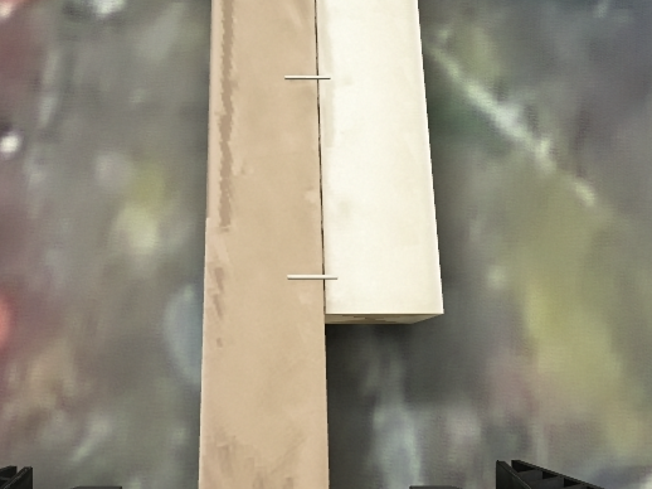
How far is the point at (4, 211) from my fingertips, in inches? Around 3.7 in to the point at (4, 211).
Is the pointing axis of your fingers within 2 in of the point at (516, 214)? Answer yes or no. No.
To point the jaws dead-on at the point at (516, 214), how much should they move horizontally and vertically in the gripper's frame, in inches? The gripper should go 2.6 in to the right and 2.4 in up.
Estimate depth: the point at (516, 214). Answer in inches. I'd say 5.6 in.
